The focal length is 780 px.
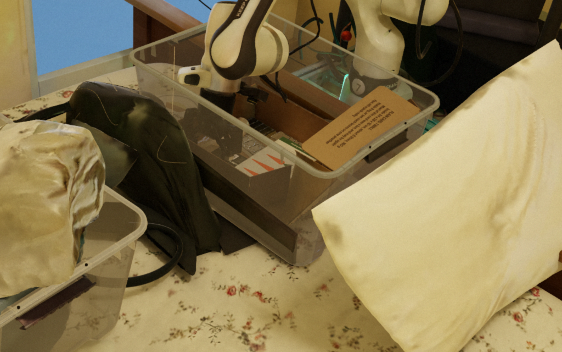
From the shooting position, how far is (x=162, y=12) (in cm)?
205.1

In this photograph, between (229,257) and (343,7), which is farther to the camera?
(343,7)

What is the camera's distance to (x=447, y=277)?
1.259 metres

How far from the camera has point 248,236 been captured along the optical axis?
61.06 inches

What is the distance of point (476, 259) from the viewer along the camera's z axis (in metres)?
1.296

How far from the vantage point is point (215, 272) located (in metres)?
1.496

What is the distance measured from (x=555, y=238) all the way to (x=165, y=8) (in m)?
1.172

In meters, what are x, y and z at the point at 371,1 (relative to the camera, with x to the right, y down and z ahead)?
(0.198, -0.379, 1.691)

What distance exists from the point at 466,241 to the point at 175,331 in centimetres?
53.1

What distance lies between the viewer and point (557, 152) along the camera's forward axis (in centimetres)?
145.8

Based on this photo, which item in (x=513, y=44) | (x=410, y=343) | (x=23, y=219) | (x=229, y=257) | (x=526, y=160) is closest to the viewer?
(x=23, y=219)

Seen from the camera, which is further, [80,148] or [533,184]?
[533,184]

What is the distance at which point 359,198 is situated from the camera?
3.908ft

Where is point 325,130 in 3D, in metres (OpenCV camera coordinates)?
(0.082, -0.085, 1.444)

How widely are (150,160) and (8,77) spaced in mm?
744

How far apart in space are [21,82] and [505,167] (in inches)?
52.27

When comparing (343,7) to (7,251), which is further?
(343,7)

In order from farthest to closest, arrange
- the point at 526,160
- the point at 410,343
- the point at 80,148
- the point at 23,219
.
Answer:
the point at 526,160, the point at 410,343, the point at 80,148, the point at 23,219

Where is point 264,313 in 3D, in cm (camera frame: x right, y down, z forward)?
(-3.1, 25.1, 141.8)

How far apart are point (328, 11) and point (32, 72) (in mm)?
1179

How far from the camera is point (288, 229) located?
144.1 centimetres

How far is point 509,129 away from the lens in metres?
1.377

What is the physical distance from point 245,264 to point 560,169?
623 mm
